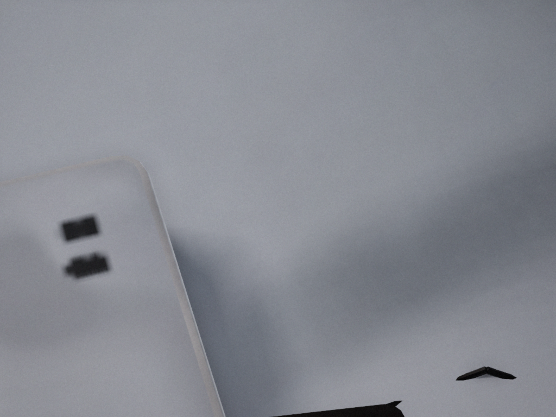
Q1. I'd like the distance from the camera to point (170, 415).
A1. Approximately 0.349 meters.

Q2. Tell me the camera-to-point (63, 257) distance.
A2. Approximately 0.375 meters.

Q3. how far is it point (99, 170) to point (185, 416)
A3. Looks like 0.082 meters.

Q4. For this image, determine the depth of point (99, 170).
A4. Maybe 0.392 meters.

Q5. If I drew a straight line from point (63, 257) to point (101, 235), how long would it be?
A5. Approximately 0.012 meters.

